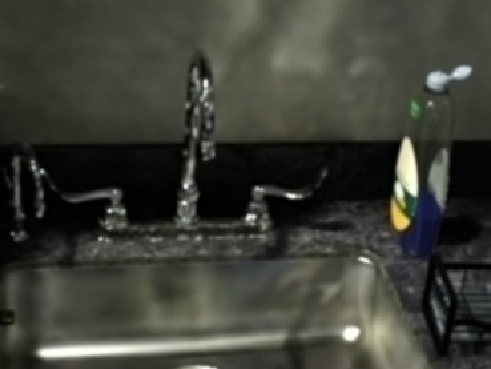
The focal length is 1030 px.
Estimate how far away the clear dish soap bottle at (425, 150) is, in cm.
149.9
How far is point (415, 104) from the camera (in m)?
1.397
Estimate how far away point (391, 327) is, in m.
1.396
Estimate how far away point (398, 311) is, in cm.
136.9
